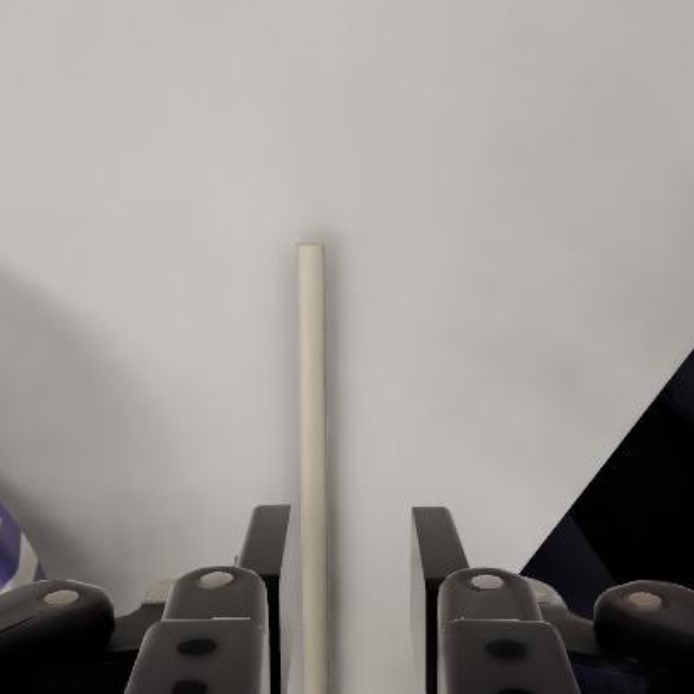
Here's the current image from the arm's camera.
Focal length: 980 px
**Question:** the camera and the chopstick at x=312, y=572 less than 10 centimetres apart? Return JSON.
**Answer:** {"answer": false}

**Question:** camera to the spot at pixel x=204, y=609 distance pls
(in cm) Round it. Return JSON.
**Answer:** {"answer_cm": 11}

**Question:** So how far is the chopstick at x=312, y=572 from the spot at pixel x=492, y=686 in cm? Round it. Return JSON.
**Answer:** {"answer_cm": 13}

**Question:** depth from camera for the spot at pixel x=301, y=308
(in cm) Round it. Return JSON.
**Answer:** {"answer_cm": 20}

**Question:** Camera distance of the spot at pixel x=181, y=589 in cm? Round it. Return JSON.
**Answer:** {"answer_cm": 12}

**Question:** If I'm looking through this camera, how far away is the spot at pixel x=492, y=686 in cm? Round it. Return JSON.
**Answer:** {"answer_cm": 9}

